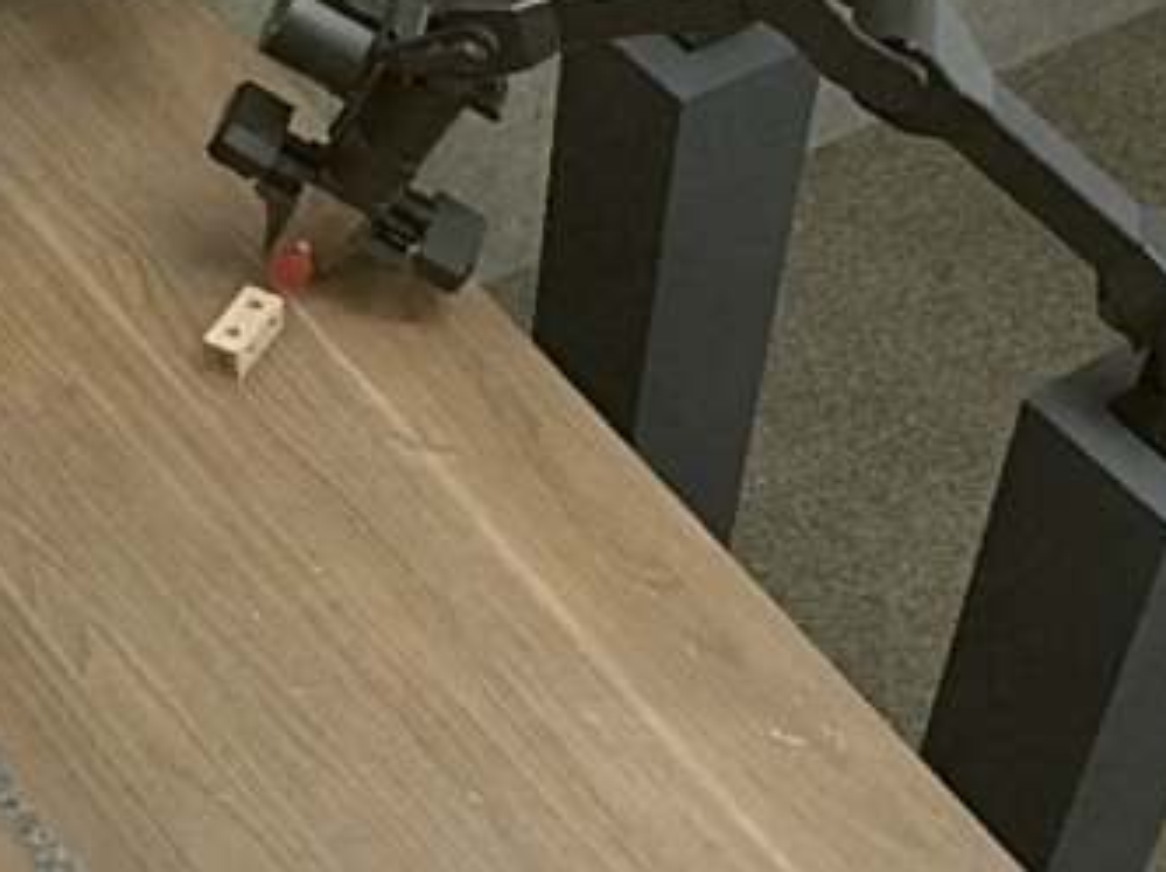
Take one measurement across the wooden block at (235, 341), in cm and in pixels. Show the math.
True size ≈ 6.6 cm
Edge pixels: (212, 370), (274, 294)
Size in pixels = √((274 - 212)² + (370 - 294)²) = 98 px
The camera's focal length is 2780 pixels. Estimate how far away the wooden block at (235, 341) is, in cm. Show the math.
Distance from the camera = focal length · true size / size in pixels = 2780 · 6.6 / 98 = 187.2 cm
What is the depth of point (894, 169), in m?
3.149
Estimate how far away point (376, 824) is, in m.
1.580
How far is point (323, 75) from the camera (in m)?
1.689
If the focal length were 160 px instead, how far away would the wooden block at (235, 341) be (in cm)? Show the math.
Distance from the camera = focal length · true size / size in pixels = 160 · 6.6 / 98 = 10.8 cm
